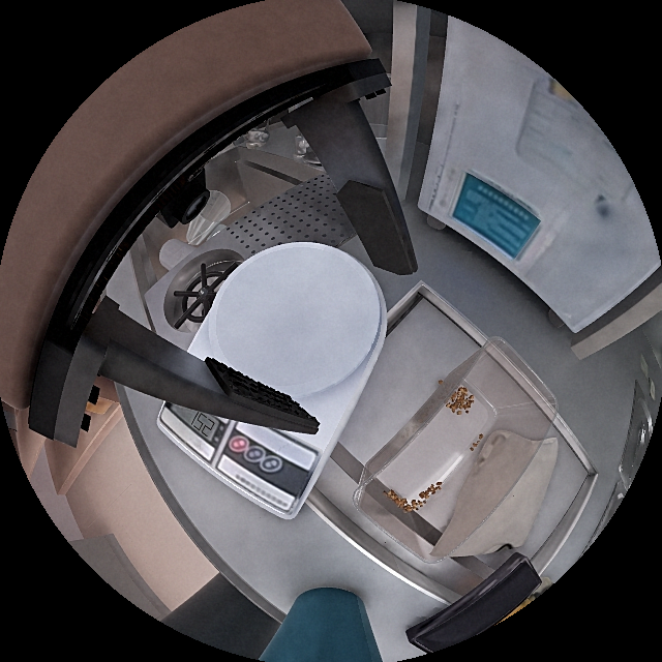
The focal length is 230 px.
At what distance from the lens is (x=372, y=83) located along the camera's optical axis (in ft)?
0.142

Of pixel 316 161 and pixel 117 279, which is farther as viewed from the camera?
pixel 316 161

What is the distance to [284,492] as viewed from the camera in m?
0.133

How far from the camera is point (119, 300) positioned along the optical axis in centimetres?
24.6

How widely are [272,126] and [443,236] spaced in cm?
61.4

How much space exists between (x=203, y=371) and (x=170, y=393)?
0.018 metres

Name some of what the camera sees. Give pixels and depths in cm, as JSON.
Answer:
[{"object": "cup rinser star", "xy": [203, 295], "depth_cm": 24.4}]

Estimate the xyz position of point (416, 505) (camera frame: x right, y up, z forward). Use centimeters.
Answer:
(7.5, -15.3, 15.4)

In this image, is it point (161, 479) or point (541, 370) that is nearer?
point (161, 479)

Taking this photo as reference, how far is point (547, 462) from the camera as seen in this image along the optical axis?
0.139 metres

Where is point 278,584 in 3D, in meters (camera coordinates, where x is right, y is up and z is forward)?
(-0.045, -0.217, 0.109)

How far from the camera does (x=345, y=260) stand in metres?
0.193

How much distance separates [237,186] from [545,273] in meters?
0.720

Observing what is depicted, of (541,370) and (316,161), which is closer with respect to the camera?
(541,370)

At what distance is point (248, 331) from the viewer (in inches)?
6.66

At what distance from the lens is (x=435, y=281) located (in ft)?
0.728

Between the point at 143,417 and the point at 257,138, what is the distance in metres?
0.577

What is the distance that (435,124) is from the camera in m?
0.141
